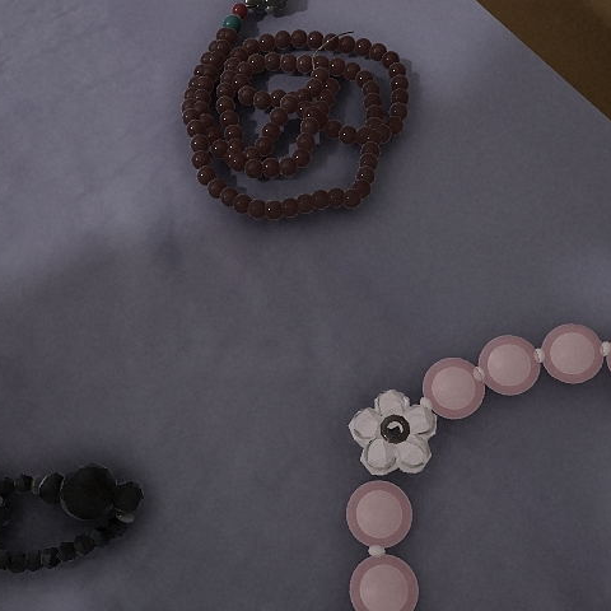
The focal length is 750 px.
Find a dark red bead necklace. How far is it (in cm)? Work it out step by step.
Location: (194, 117)
Edge pixels: (193, 75), (377, 159)
Apparent span = sqrt((377 - 193)^2 + (159 - 75)^2) = 202 px
Real span: about 5.4 cm
Distance from the camera = focal length * real span / apparent span = 750 * 5.4 / 202 = 20.0 cm
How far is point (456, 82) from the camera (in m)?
0.20
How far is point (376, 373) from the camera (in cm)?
16.4
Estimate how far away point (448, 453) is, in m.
0.16
